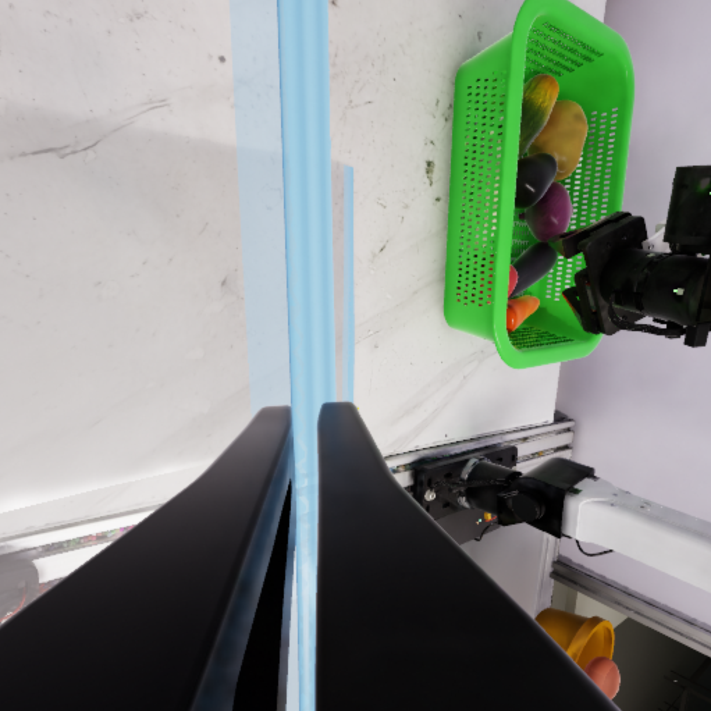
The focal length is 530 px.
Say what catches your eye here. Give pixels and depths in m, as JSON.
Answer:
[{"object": "green plastic basket", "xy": [596, 68], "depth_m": 0.666}]

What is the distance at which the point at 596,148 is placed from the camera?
696 millimetres

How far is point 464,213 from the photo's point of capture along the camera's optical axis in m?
0.60

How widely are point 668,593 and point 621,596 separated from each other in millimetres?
67

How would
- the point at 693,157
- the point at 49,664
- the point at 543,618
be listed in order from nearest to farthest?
1. the point at 49,664
2. the point at 693,157
3. the point at 543,618

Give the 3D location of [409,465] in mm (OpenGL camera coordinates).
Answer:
(67, -138, -649)

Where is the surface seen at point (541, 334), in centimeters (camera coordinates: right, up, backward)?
(24.3, 2.6, -70.1)

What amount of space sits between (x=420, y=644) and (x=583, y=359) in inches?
37.06

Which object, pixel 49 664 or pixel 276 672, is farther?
pixel 276 672

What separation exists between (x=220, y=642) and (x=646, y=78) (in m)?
0.99

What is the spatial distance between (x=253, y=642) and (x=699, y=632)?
36.49 inches

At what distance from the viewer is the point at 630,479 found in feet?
2.78

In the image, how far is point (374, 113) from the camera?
53.8cm

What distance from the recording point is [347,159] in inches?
20.56

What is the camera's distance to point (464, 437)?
2.325 ft

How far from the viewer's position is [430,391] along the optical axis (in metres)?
0.65

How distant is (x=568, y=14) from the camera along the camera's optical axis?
0.56 m

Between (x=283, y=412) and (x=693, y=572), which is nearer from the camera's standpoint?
(x=283, y=412)
